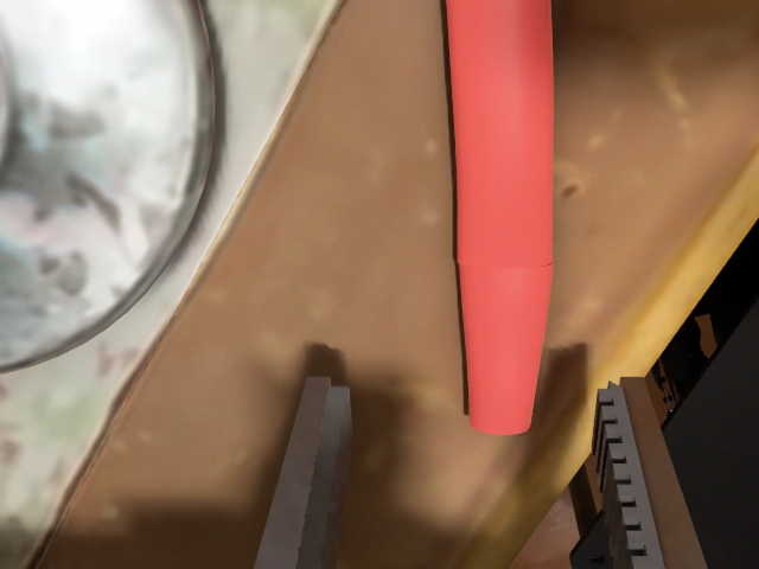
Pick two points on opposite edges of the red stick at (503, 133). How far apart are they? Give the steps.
Actual span ≈ 1.6 cm
Edge pixels: (455, 135), (553, 131)
Span in the image = √((553 - 455)² + (135 - 131)²) = 98 px
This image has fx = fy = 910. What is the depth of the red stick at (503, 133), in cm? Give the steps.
Distance = focal length × actual span / span in the image = 910 × 1.6 / 98 = 14.9 cm
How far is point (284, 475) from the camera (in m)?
0.124
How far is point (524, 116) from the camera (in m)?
0.146
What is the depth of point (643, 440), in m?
0.130
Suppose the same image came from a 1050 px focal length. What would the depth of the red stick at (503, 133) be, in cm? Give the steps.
Distance = focal length × actual span / span in the image = 1050 × 1.6 / 98 = 17.1 cm
